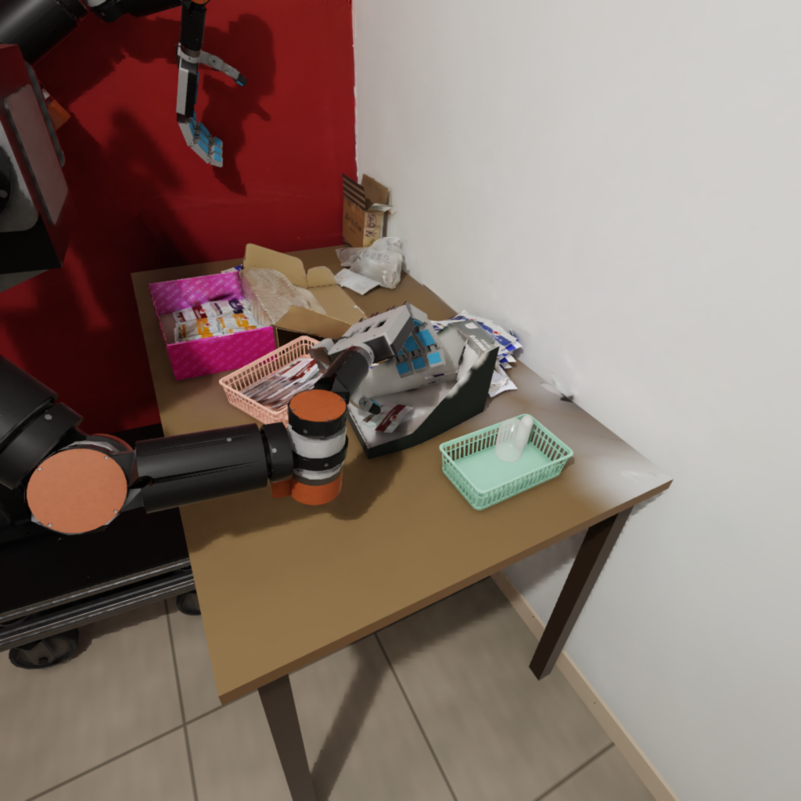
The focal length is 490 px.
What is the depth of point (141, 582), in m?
1.184
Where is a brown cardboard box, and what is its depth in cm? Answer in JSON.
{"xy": [357, 217], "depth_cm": 153.0}
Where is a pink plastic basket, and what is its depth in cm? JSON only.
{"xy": [267, 418], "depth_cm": 88.4}
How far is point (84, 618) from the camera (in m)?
1.100
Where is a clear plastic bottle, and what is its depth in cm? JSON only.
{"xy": [508, 433], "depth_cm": 80.9}
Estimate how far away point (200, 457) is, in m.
0.505
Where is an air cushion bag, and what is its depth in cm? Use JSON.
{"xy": [388, 277], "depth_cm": 137.8}
